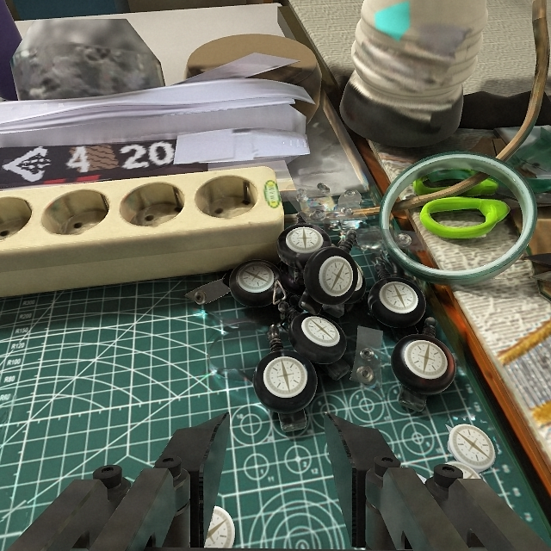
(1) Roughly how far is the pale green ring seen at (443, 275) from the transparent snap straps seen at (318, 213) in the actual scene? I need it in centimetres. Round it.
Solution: 8 centimetres
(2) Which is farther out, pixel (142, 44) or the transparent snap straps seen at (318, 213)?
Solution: pixel (142, 44)
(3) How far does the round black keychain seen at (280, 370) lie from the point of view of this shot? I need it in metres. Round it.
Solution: 0.20 metres
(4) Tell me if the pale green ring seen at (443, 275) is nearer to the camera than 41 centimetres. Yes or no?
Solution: yes
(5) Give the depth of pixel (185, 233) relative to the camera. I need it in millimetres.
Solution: 234 millimetres
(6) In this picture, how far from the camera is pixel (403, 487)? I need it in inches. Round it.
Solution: 3 inches
